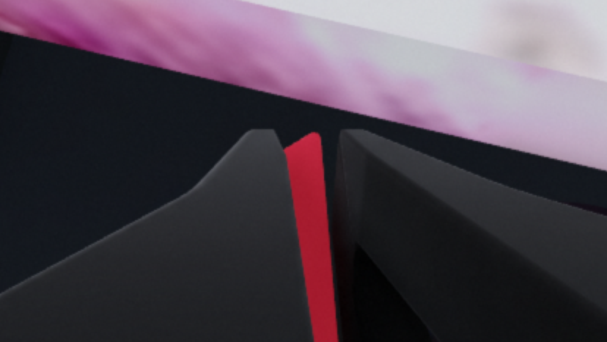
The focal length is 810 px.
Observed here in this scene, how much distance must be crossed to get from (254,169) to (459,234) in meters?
0.020

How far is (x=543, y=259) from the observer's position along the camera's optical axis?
43 mm

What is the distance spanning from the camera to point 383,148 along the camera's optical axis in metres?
0.077

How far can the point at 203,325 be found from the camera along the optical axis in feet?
0.106

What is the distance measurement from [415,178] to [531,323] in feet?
0.074

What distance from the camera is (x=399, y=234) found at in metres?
0.065

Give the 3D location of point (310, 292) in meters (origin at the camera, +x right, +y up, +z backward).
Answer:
(0.001, -0.014, -0.093)

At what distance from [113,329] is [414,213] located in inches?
1.31

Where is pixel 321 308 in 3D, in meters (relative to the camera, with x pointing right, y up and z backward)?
(0.002, -0.015, -0.093)

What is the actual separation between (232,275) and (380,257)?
0.034 m

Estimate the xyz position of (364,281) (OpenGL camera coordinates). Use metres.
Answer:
(0.006, -0.011, -0.084)

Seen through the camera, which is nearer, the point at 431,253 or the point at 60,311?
the point at 60,311

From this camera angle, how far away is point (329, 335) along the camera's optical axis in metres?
0.092

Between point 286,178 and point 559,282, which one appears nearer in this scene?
point 559,282

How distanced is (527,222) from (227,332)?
25 mm

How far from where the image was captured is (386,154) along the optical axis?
74 mm

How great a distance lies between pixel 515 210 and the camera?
0.175 ft

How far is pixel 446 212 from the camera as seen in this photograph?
54mm

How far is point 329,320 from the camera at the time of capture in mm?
92
